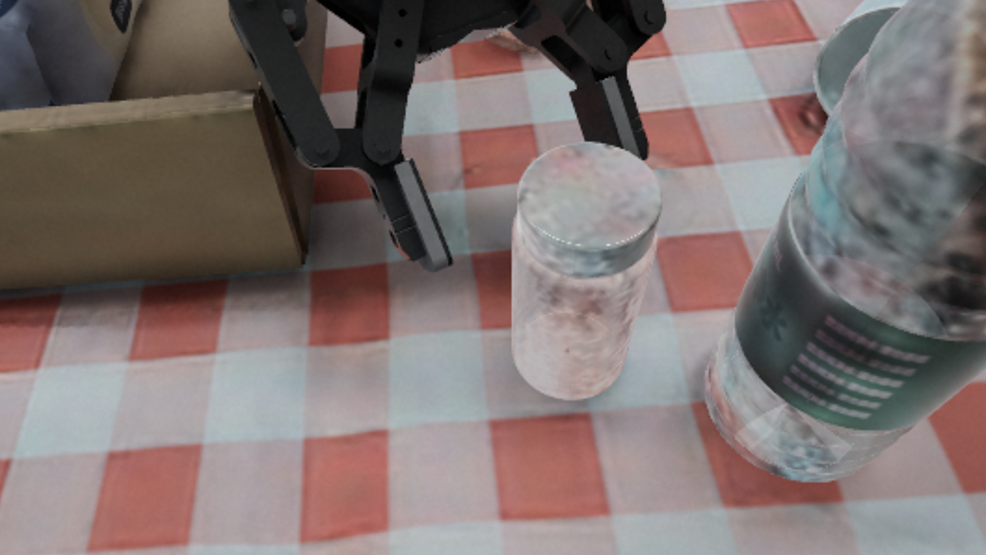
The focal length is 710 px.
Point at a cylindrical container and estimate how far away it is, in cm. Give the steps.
Location: (559, 326)
Opposite edges: (511, 303), (636, 318)
Size in the image = √((636 − 511)² + (318 − 303)²) = 126 px
True size ≈ 4.3 cm
Depth = focal length × true size ÷ size in the image = 710 × 4.3 ÷ 126 = 24.2 cm
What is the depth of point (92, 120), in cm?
25.4
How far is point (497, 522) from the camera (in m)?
0.261
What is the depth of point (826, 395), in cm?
20.3
